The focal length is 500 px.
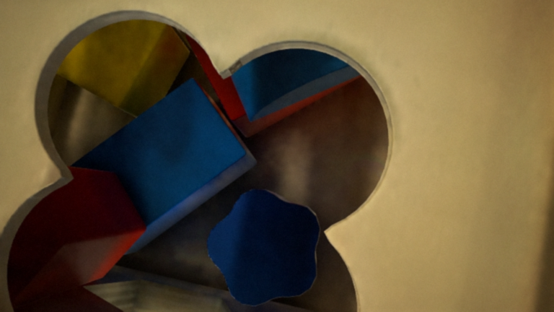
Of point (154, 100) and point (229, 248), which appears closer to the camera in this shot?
point (229, 248)

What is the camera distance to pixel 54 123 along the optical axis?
0.585ft

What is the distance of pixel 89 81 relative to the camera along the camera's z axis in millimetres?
149

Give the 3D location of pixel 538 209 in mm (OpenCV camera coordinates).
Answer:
(26, 5, 49)

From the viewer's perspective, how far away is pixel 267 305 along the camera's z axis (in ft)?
0.528

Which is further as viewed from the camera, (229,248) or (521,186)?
(229,248)

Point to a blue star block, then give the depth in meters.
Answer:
(247, 253), 0.133 meters

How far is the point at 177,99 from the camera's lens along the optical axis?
0.482 ft

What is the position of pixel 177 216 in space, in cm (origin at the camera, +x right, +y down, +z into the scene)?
(-3.2, 2.0, 16.1)

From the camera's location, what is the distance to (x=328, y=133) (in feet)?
0.569

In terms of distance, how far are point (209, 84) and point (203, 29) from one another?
0.126 metres

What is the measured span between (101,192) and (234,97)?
0.146 feet

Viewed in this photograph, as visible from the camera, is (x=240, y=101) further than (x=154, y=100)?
No

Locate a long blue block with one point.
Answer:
[162, 144]

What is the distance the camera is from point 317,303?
16.8 centimetres

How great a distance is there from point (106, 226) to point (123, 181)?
2.9cm

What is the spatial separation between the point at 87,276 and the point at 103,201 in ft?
0.067

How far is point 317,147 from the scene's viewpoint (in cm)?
17.3

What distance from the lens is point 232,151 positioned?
0.144 m
